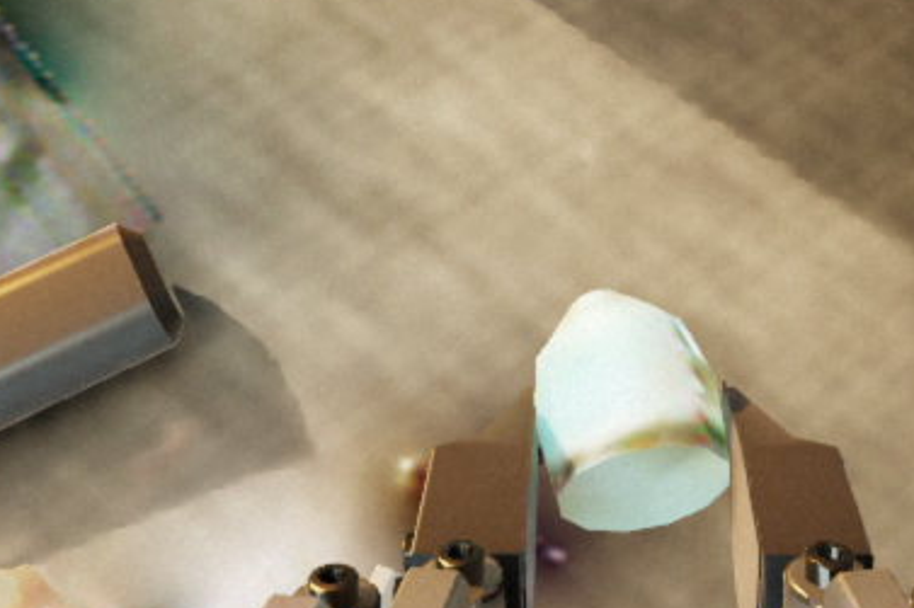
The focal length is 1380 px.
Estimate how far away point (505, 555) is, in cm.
15.2
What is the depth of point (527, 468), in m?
0.17
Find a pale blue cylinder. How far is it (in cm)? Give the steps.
Position in the image: (621, 437)
Opposite edges: (603, 290), (650, 527)
Size in the image = sqrt((650 - 603)^2 + (527 - 290)^2) = 242 px
Real size: about 3.5 cm
Distance = focal length * real size / size in the image = 1380 * 3.5 / 242 = 20.0 cm
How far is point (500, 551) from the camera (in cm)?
15.3
